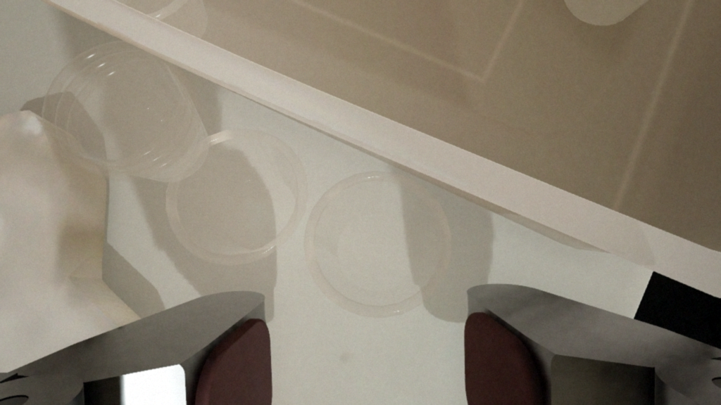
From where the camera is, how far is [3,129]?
0.437 feet

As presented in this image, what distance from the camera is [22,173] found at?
0.422ft

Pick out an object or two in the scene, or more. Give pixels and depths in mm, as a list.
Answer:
- clear cup [223,188]: 144 mm

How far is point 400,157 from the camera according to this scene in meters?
0.09

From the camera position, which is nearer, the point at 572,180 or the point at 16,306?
the point at 16,306

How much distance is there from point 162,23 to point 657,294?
2.472 ft

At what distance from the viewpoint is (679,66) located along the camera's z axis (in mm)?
157

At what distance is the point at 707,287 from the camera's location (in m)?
0.08

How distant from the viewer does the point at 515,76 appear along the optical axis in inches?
6.23

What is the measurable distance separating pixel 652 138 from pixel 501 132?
0.06 m

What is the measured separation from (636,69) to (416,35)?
94mm

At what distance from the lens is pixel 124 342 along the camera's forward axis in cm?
7.4

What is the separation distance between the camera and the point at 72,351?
71mm

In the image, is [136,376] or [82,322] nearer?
[136,376]

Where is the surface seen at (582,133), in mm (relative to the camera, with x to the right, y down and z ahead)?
(90, -28, 151)

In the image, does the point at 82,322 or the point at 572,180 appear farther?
the point at 572,180

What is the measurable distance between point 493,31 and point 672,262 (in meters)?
0.12

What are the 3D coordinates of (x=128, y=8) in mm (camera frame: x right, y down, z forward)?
(-60, -50, 96)
